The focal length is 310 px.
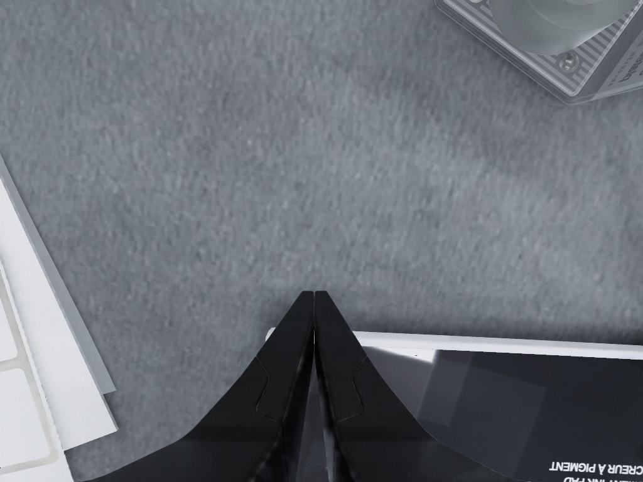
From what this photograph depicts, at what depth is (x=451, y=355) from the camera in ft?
0.448

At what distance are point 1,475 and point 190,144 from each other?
185 mm

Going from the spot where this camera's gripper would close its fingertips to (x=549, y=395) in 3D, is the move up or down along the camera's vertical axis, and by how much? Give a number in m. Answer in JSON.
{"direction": "down", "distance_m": 0.047}

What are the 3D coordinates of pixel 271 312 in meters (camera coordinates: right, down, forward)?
(-0.024, 0.035, 0.152)

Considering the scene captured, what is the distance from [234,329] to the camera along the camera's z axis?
0.500 feet

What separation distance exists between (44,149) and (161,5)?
8.5cm

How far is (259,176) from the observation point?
147mm

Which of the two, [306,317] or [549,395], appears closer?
[306,317]

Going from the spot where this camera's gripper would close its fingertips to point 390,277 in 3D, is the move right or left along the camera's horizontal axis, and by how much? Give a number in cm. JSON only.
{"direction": "right", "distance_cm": 3.6}

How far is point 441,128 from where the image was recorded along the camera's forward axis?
146mm

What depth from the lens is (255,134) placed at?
14.5cm

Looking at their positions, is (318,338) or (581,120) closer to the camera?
(318,338)

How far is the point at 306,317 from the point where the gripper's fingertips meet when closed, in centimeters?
2.0

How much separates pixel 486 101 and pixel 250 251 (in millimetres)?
130

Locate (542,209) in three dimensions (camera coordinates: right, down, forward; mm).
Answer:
(105, -15, 149)

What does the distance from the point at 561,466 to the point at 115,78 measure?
0.877 ft

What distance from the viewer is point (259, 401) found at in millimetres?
61

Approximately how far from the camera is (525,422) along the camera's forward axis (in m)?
0.139

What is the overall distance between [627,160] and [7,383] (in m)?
0.310

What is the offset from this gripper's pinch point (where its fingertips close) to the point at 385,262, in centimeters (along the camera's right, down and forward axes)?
(3.4, -1.1, 4.2)

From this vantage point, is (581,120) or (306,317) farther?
(581,120)

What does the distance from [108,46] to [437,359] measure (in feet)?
0.667

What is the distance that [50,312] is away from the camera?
5.84 inches

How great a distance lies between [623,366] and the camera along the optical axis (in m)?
0.137

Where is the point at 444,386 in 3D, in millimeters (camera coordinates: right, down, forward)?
(54, 64, 137)
